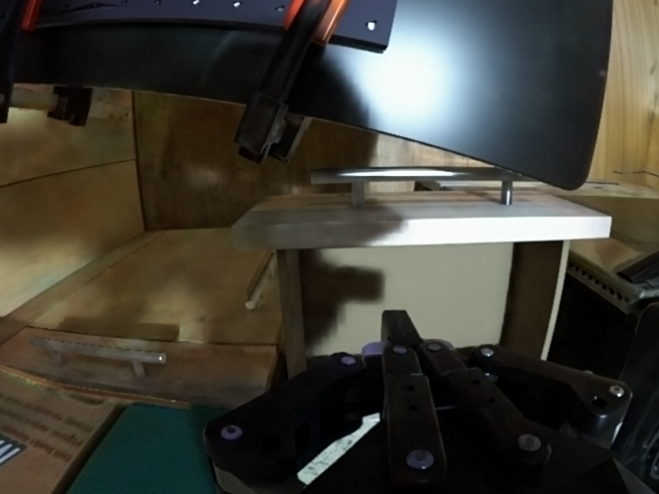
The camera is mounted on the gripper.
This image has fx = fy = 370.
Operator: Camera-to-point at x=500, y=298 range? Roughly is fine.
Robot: About 14 inches.
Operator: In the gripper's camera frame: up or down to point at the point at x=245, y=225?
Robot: It has to go up to point at the point at x=245, y=225.
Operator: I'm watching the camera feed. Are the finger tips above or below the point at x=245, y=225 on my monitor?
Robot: In the photo, the finger tips are below the point at x=245, y=225.
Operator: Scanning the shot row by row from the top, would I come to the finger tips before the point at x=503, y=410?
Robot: Yep.
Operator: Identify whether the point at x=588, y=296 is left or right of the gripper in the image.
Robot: Looks like right.
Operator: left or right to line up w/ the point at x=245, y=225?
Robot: Left, as far as I can tell.
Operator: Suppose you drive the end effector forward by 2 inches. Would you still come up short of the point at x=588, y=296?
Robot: Yep.
